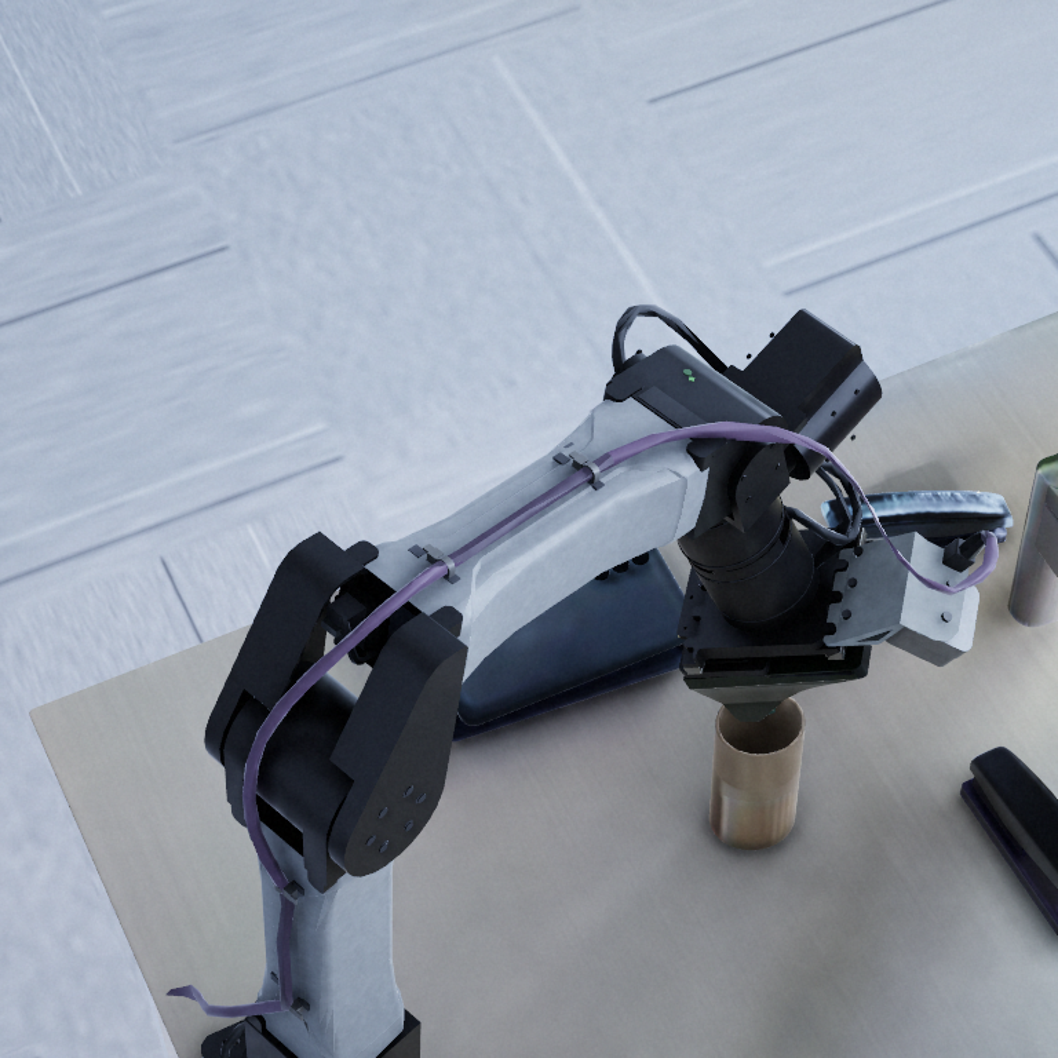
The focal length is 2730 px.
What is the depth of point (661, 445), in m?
1.270
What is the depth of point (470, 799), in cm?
165.5
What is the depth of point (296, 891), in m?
1.249
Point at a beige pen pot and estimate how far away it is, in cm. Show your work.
Position in the image: (741, 781)
Opposite edges: (712, 769), (800, 775)
Size in pixels = sqrt((800 - 712)^2 + (775 - 769)^2) = 88 px
Actual size ≈ 5.2 cm
Distance from the camera = focal length * actual size / size in pixels = 2730 * 5.2 / 88 = 161.3 cm
